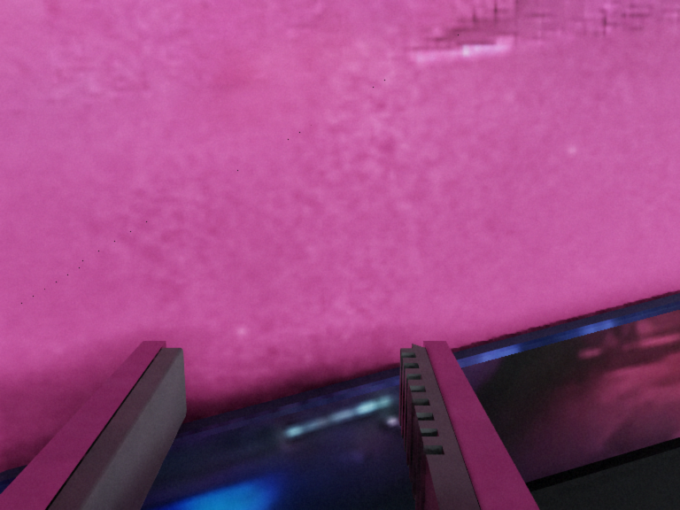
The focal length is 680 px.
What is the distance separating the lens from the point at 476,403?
0.279ft

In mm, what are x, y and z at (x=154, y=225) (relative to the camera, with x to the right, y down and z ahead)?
(-32, -5, 118)

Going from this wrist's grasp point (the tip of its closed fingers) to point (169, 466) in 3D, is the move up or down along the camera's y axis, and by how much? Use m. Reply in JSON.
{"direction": "down", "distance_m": 0.018}

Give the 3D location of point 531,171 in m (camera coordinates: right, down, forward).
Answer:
(0.037, -0.016, 0.132)

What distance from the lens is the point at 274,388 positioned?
0.129 meters

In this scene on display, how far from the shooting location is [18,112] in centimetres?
10.9

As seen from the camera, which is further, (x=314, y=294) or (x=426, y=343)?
(x=314, y=294)

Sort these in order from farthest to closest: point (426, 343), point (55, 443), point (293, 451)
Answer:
point (293, 451) → point (426, 343) → point (55, 443)

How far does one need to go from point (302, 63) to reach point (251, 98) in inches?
0.43

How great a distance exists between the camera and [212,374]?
0.413 feet

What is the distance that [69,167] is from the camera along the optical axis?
0.368ft

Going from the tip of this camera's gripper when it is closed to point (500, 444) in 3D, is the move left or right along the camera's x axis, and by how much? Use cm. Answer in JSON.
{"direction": "right", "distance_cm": 2.5}

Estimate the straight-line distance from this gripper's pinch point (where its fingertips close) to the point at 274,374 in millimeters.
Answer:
22

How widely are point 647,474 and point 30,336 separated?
0.414 ft

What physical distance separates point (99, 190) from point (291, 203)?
3.3cm

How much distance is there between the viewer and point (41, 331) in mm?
117

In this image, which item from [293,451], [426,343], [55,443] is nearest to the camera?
[55,443]

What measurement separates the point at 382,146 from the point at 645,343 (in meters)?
0.070

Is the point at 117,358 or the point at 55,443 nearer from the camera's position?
the point at 55,443

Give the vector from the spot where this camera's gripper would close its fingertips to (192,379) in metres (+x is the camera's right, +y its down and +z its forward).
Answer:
(-0.020, 0.003, 0.018)

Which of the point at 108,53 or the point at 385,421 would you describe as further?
the point at 385,421

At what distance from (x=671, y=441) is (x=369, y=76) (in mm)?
102

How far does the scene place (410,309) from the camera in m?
0.133

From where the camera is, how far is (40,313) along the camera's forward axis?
0.116 meters

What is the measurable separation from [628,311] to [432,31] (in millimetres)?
69

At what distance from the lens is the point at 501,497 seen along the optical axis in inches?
2.56

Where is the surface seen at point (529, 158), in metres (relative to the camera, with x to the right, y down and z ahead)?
(0.037, -0.019, 0.132)
